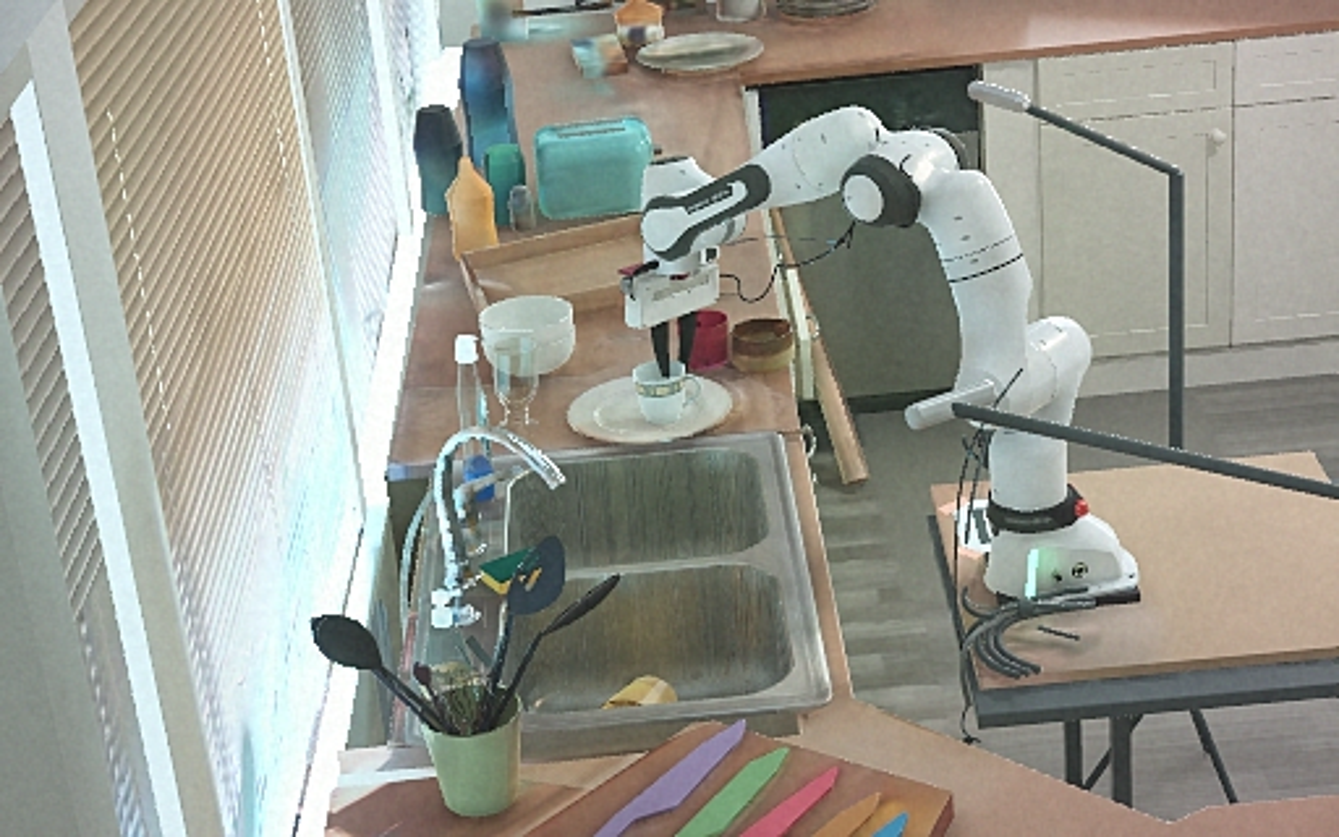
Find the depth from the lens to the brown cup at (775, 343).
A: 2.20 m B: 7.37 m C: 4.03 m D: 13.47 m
C
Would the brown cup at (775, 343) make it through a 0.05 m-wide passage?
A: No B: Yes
A
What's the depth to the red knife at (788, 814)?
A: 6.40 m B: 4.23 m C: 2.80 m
C
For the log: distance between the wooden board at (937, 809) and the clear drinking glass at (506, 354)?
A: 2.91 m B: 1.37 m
B
